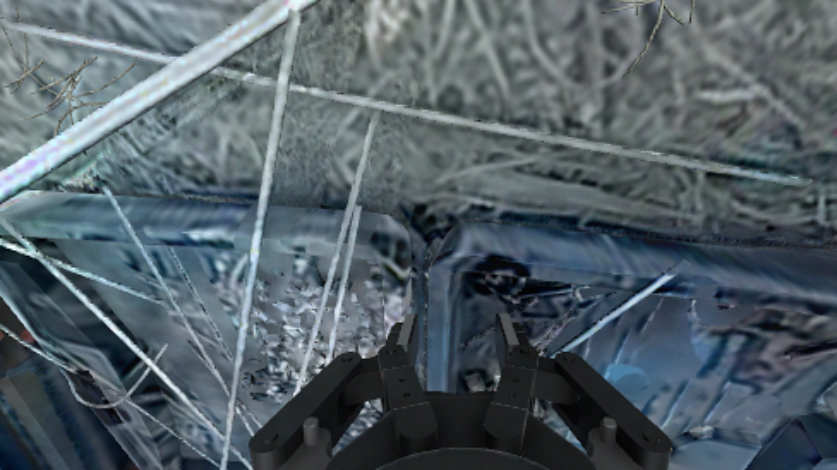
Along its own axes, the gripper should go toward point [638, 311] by 11.0 centimeters to the right and 0.4 centimeters up.
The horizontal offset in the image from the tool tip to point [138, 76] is 19.2 centimeters to the left.
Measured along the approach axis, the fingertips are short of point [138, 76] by 5.4 centimeters.
